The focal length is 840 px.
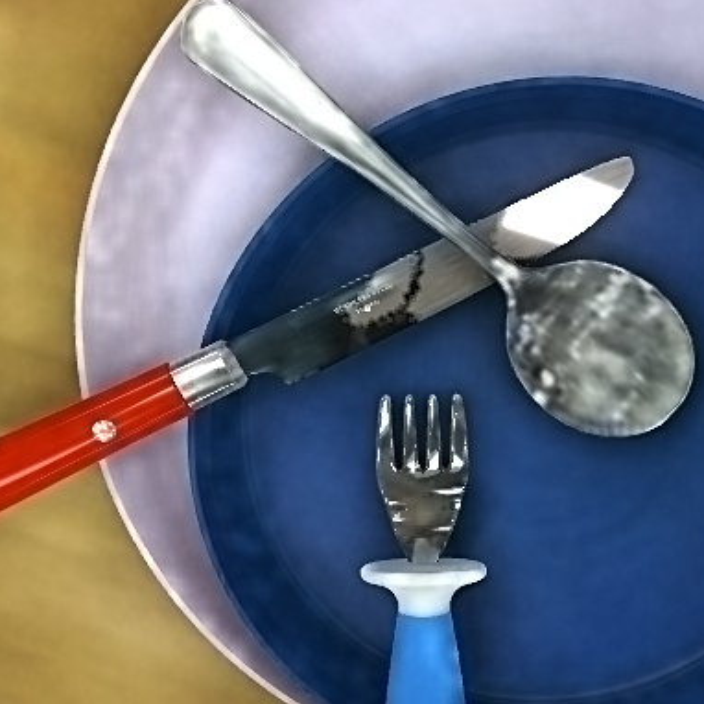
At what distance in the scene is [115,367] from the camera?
0.227 m

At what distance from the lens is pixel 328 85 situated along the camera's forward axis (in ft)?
0.701

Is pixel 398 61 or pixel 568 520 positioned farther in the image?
pixel 568 520

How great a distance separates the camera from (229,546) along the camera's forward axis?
0.752 ft

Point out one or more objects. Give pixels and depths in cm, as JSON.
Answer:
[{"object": "red handled utensil", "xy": [118, 408], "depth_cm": 20.4}, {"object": "silver spoon", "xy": [564, 327], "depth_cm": 21.7}]

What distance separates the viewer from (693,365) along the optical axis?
209 millimetres

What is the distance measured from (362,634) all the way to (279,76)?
0.156m

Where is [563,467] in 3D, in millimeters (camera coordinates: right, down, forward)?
(58, 32, 230)

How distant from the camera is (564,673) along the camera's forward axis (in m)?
0.245

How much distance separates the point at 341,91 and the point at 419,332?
0.066 metres

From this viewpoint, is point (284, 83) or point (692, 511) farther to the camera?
point (692, 511)

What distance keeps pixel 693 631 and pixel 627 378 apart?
81 mm

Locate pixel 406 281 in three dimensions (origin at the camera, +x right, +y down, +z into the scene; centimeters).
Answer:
(1.4, -1.8, 20.8)

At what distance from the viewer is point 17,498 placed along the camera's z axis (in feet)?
0.688

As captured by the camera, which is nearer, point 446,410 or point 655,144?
point 655,144

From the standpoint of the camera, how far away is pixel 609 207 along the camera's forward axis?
0.689 feet

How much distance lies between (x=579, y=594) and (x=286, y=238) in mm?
130

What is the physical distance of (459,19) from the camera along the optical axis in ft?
0.678
